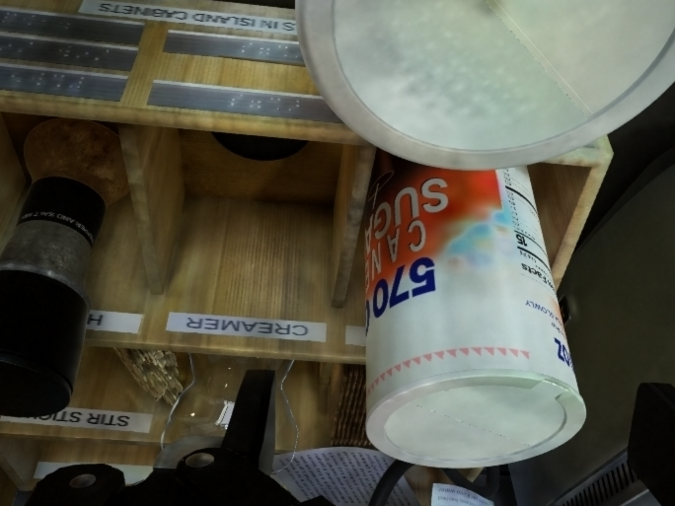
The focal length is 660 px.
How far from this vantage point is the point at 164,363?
0.363 meters

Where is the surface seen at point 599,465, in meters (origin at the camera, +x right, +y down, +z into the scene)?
(0.140, 0.113, 0.352)

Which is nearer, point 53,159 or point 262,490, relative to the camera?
point 262,490

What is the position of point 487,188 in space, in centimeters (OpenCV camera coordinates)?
(5.9, -2.5, 26.0)

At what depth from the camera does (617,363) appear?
0.343m

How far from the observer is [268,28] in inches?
11.60

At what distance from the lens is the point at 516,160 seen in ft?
0.483

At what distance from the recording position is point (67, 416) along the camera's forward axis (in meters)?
0.390

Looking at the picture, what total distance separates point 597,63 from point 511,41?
0.019m

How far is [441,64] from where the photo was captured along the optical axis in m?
0.128

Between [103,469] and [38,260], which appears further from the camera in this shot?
[38,260]

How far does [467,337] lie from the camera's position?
0.217 m

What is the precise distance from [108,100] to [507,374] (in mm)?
179

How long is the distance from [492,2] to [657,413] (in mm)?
95

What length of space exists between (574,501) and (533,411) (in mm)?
189

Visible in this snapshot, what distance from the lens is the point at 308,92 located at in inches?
10.66

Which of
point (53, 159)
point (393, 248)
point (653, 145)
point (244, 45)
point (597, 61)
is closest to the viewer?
point (597, 61)
